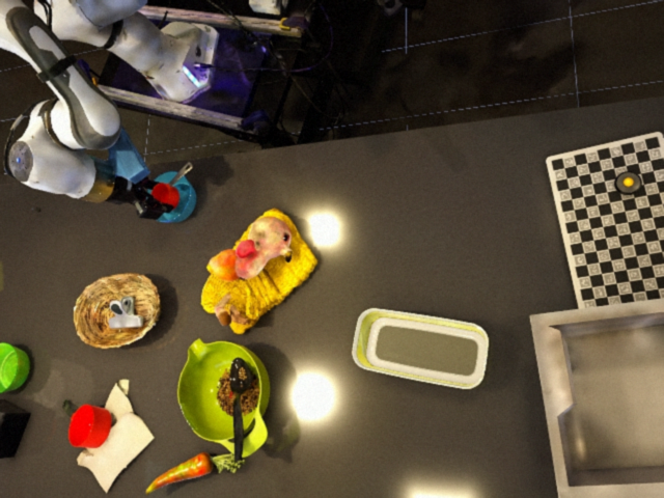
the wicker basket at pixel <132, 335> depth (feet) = 4.2
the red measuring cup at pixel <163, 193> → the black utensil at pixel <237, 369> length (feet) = 1.5
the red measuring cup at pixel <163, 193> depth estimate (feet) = 4.4
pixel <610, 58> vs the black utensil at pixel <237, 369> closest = black utensil at pixel <237, 369>
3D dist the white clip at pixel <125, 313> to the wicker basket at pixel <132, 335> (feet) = 0.2
